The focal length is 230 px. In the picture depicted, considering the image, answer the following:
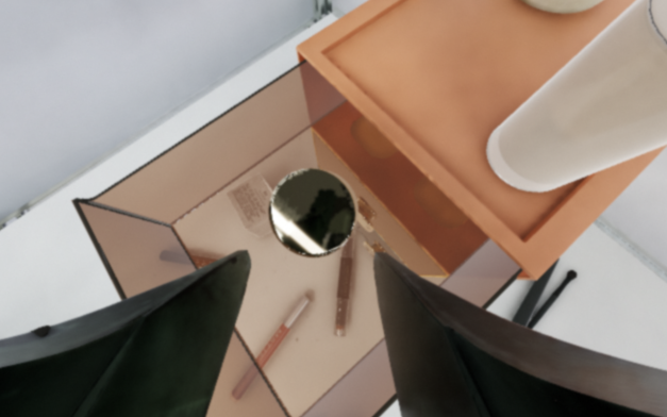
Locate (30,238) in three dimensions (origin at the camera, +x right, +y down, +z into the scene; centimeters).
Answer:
(-44.5, 4.4, 33.0)

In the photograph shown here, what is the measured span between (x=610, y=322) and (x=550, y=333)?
0.249 feet

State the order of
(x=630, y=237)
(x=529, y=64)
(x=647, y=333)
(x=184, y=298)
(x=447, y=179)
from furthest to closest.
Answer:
(x=630, y=237) → (x=647, y=333) → (x=529, y=64) → (x=447, y=179) → (x=184, y=298)

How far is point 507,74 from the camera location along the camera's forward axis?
12.3 cm

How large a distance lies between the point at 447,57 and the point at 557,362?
0.14 metres

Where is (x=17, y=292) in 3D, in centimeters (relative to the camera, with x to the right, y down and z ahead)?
(-43.6, 11.5, 31.0)

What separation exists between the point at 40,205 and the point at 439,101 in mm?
554

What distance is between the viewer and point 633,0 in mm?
136

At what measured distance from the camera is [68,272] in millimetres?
315

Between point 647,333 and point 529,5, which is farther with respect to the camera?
point 647,333

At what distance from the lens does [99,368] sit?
0.04 metres

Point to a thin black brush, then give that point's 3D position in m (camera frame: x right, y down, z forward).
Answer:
[559,290], at (0.285, 0.104, 0.290)

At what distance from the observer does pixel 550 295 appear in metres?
0.29

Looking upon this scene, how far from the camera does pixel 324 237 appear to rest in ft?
0.45

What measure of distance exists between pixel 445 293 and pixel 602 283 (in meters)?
0.40

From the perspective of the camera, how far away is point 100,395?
0.140 ft

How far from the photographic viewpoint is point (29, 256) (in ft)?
1.06

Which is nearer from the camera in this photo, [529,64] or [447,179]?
[447,179]
